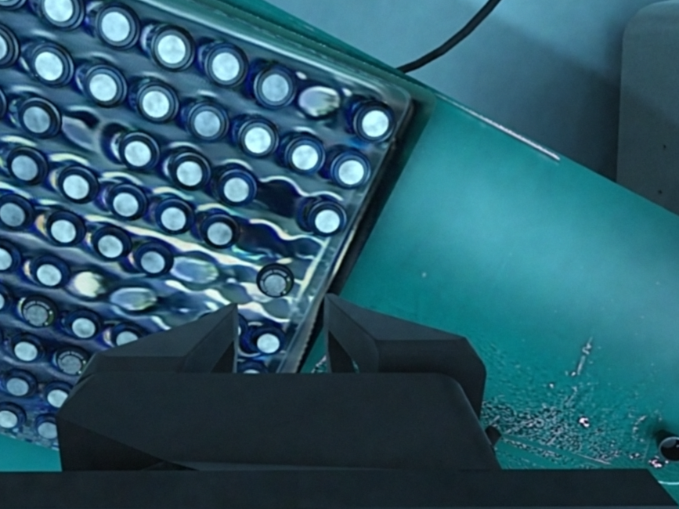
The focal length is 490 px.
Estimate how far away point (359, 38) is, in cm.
88.5
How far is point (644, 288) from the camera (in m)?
0.221
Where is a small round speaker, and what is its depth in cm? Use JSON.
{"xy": [278, 284], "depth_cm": 20.1}
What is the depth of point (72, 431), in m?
0.079
